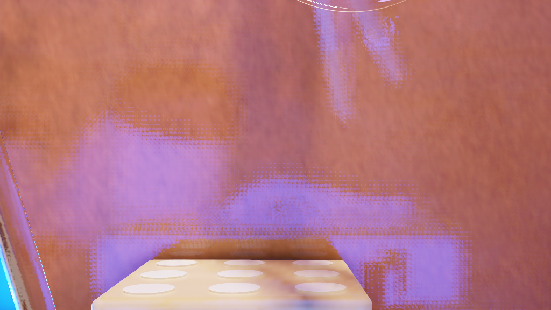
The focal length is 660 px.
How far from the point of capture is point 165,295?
0.136m

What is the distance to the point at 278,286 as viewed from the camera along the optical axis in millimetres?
145

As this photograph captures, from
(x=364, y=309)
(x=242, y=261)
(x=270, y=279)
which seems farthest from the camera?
(x=242, y=261)

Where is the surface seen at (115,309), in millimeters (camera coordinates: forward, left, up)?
(132, 32, -31)

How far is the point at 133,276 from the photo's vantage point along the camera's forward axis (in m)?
0.159

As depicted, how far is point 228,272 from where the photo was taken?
16.3 cm

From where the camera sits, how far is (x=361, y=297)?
0.436ft

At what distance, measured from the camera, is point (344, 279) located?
154 millimetres

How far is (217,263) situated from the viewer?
18.0cm

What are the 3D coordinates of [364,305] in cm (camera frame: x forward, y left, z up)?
(13.2, -1.8, -3.0)

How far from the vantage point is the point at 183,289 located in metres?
0.142

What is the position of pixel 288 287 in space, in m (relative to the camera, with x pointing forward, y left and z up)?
(0.143, -0.003, -0.029)

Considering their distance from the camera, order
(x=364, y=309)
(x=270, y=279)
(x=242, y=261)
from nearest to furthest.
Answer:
(x=364, y=309)
(x=270, y=279)
(x=242, y=261)

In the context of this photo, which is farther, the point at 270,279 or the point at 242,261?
the point at 242,261

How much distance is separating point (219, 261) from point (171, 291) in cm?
4.5

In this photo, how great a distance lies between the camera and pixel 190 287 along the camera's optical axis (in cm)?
14.5

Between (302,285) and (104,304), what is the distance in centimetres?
4.2

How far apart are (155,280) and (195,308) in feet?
0.080

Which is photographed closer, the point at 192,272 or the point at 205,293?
the point at 205,293

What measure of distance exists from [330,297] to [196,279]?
37 millimetres

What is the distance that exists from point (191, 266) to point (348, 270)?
0.136 ft
